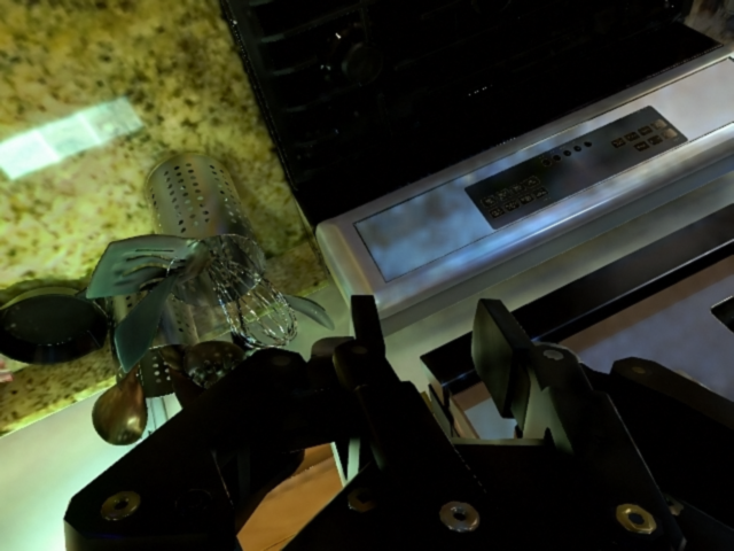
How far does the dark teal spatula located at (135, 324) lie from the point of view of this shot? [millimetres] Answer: I'd estimate 577 mm.
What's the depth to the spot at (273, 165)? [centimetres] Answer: I'd say 79.1 cm.
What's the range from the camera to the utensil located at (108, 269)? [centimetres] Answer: That's 52.5 cm.
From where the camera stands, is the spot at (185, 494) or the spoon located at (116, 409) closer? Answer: That would be the spot at (185, 494).
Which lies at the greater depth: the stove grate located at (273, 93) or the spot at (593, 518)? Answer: The stove grate located at (273, 93) is farther.
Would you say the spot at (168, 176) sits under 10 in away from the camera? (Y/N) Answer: N
